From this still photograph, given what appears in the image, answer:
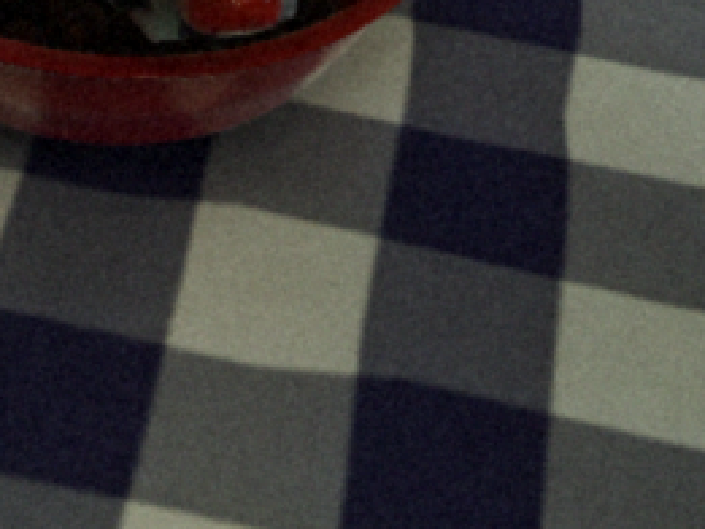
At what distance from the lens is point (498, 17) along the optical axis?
17.38 inches

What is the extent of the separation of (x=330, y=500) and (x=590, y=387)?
0.07m

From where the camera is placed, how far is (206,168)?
392 mm

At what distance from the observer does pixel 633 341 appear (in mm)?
376

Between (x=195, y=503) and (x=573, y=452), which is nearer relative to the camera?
(x=195, y=503)

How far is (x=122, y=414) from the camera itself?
34.4cm

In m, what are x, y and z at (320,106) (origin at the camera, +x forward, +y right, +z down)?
(0.410, -0.008, -0.040)

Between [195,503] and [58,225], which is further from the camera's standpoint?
[58,225]

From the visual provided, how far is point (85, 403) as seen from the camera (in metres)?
0.34

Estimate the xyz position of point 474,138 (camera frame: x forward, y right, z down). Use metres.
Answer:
(0.411, 0.031, -0.032)

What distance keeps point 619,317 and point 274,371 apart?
8.3 centimetres

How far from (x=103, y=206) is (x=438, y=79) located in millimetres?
98

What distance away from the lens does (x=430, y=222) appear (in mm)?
391

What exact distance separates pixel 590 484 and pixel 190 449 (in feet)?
0.28

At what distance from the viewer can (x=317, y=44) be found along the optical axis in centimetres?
34.3

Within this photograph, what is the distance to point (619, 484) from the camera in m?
0.35

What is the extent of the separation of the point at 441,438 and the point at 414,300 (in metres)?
0.04

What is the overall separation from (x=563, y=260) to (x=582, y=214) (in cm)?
1.6

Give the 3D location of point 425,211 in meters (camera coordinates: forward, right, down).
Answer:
(0.393, 0.017, -0.013)

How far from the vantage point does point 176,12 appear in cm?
28.2
